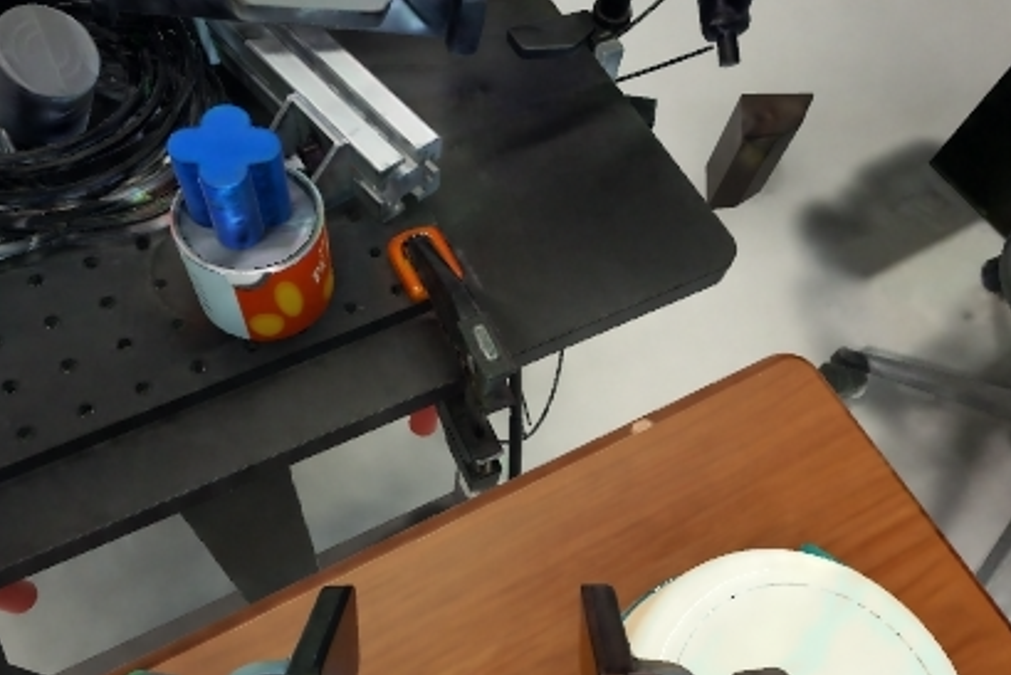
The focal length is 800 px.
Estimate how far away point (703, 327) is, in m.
1.304
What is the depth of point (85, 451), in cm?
36.1
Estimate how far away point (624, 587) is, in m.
0.318
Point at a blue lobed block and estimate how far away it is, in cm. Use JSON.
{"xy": [231, 174], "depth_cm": 31.4}
